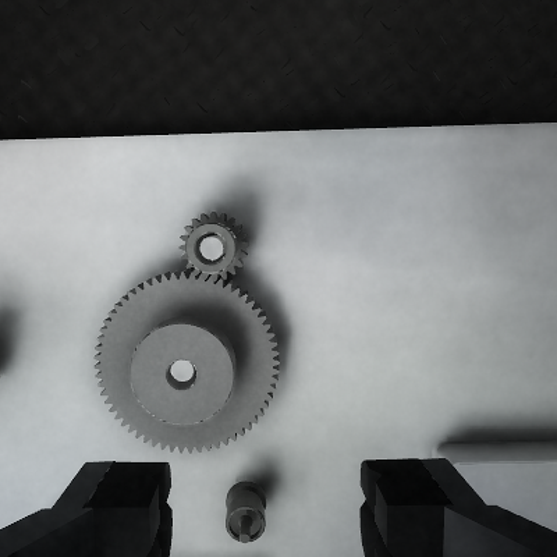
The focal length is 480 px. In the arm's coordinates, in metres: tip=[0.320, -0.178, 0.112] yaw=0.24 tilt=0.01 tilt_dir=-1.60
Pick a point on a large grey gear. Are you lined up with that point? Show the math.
Large grey gear: pixel (242, 362)
Spot straight below the gripper: (261, 373)
Offset right in the image ≈ -0.005 m
Offset up in the image ≈ 0.004 m
Image right, in the arm's axes = (cos(yaw), sin(yaw)) = (cos(0.24), sin(0.24)) = (0.971, 0.238)
Image up, in the arm's axes = (-sin(yaw), cos(yaw)) = (-0.238, 0.971)
Move = offset right × image right + offset up × image up = -0.005 × (0.971, 0.238) + 0.004 × (-0.238, 0.971) = (-0.006, 0.003) m
New position = tip + move = (0.320, -0.178) + (-0.006, 0.003) = (0.314, -0.175) m
Length of the move = √((-0.006)² + 0.003²) = 0.007 m
Lined up (within 0.02 m)? 0.007 < 0.02, so yes
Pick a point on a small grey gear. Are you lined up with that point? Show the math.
Small grey gear: pixel (216, 269)
Spot straight below the gripper: (261, 373)
Offset right in the image ≈ -0.013 m
Offset up in the image ≈ 0.037 m
Image right, in the arm's axes = (cos(yaw), sin(yaw)) = (cos(0.24), sin(0.24)) = (0.971, 0.238)
Image up, in the arm's axes = (-sin(yaw), cos(yaw)) = (-0.238, 0.971)
Move = offset right × image right + offset up × image up = -0.013 × (0.971, 0.238) + 0.037 × (-0.238, 0.971) = (-0.021, 0.033) m
New position = tip + move = (0.320, -0.178) + (-0.021, 0.033) = (0.299, -0.145) m
Length of the move = √((-0.021)² + 0.033²) = 0.039 m
Lined up (within 0.02 m)? 0.039 ≥ 0.02, so no
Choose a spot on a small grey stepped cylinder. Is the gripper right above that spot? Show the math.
Small grey stepped cylinder: pixel (252, 522)
Spot straight below the gripper: (261, 373)
Offset right in the image ≈ -0.003 m
Offset up in the image ≈ -0.051 m
Image right, in the arm's axes = (cos(yaw), sin(yaw)) = (cos(0.24), sin(0.24)) = (0.971, 0.238)
Image up, in the arm's axes = (-sin(yaw), cos(yaw)) = (-0.238, 0.971)
Move = offset right × image right + offset up × image up = -0.003 × (0.971, 0.238) + (-0.051) × (-0.238, 0.971) = (0.009, -0.050) m
New position = tip + move = (0.320, -0.178) + (0.009, -0.050) = (0.329, -0.228) m
Length of the move = √(0.009² + (-0.050)²) = 0.051 m
Lined up (within 0.02 m)? 0.051 ≥ 0.02, so no
